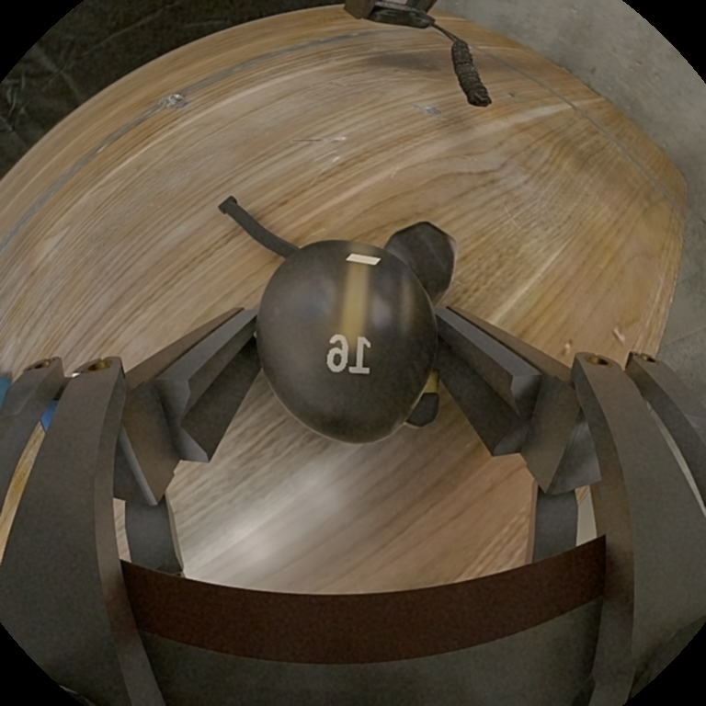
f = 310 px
Query: the depth at the point at (378, 101), in inches? No need to be exact. Tell me briefly.
Result: The camera is 8 inches from the point at (378, 101).
Query: What's the as-the-crow-flies distance from the black stopwatch at (386, 12) to the black braided strap at (469, 73), in inches? No need to be exact. Tell me briefly.
Result: I get 5 inches.
Query: Give me the range from the camera to the black stopwatch at (386, 12). Measure in inches. No need to be exact. Tell me briefly.
Result: The black stopwatch at (386, 12) sits about 5 inches away.
Query: Would you say the black tape measure at (351, 310) lies more than 3 inches from where the camera is? Reply YES or NO.
Result: YES
